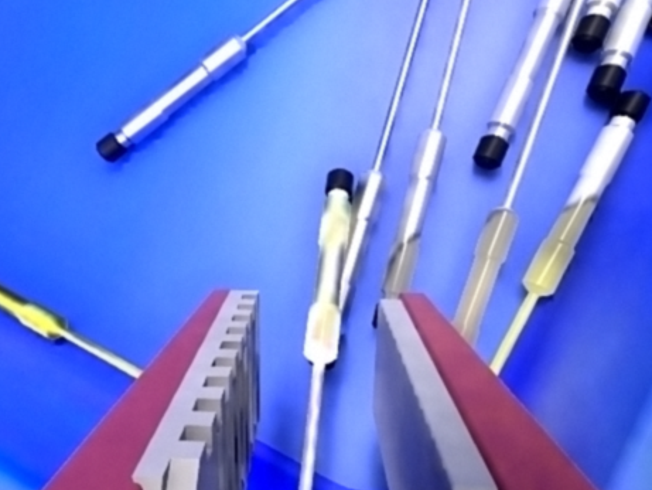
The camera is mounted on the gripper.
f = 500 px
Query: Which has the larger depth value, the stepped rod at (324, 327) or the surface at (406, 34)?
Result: surface at (406, 34)
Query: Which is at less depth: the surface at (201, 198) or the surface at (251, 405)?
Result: surface at (251, 405)
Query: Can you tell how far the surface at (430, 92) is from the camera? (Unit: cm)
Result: 11.2
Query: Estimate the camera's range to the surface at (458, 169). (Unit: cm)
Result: 10.9
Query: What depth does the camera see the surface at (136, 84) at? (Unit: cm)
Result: 12.5
